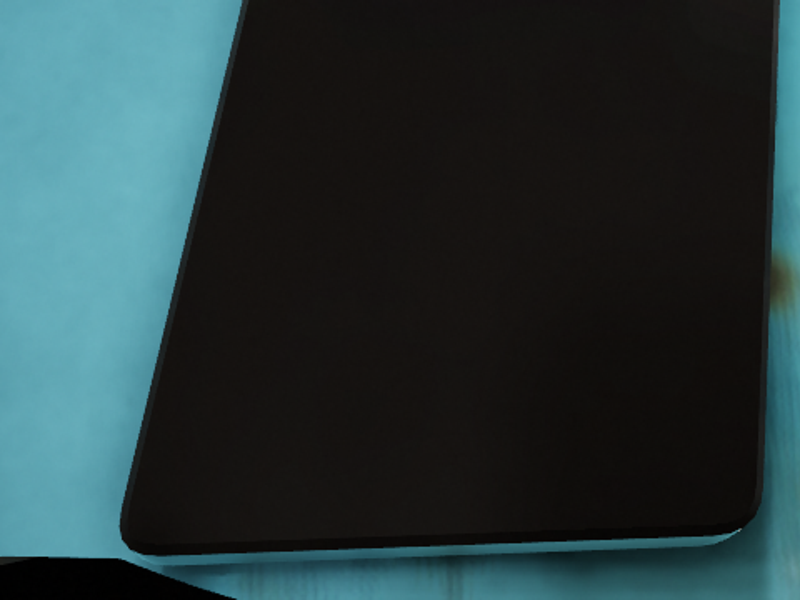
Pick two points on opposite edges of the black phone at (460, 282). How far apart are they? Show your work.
True size: about 7.7 cm
Endpoints: (175, 282), (769, 282)
Apparent size = 769 - 175 = 594 px
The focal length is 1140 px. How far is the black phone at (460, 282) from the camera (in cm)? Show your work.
Distance = focal length * true size / apparent size = 1140 * 7.7 / 594 = 14.8 cm
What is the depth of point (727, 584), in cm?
14.6
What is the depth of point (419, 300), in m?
0.147
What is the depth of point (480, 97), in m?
0.158
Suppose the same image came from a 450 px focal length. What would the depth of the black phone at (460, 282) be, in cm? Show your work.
Distance = focal length * true size / apparent size = 450 * 7.7 / 594 = 5.8 cm
